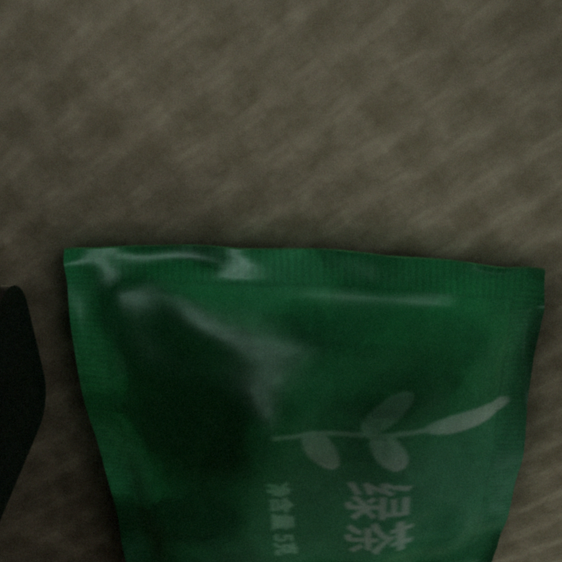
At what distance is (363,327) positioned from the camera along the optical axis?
0.369ft

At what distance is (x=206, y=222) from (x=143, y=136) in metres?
0.018

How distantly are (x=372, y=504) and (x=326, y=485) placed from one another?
0.037 ft

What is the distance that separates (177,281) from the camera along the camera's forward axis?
111 mm

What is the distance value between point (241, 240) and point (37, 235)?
35 millimetres

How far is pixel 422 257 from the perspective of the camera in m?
0.114

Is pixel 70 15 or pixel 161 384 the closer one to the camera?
pixel 70 15

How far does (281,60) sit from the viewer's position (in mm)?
96

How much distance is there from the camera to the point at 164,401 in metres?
0.123

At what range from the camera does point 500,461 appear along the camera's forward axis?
13.4 cm

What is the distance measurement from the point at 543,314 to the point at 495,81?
4.2 cm

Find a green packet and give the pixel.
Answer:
(202, 407)

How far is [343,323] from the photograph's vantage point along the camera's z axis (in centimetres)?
11.2

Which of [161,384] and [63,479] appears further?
[63,479]

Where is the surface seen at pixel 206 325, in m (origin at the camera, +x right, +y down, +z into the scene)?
(-0.013, 0.008, 0.113)

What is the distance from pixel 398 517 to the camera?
0.446ft

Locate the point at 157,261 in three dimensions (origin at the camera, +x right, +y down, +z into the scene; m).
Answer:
(-0.021, -0.003, 0.111)

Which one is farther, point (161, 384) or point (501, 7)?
point (161, 384)
